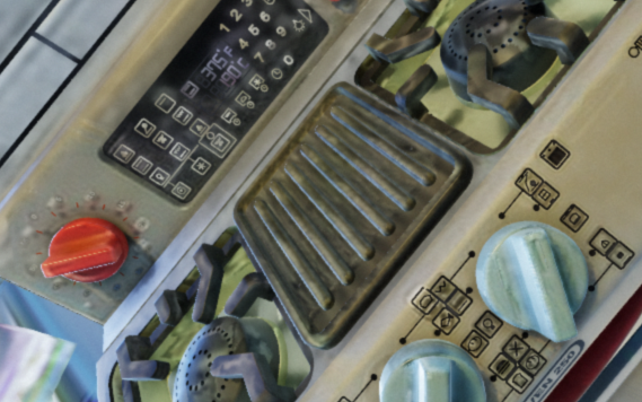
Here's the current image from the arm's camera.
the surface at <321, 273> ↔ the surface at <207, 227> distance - 4.5 inches
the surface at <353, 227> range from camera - 8.0 inches
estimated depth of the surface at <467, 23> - 8.7 inches
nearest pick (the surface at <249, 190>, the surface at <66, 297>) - the surface at <249, 190>
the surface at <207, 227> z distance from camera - 11.7 inches
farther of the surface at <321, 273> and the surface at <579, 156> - the surface at <321, 273>
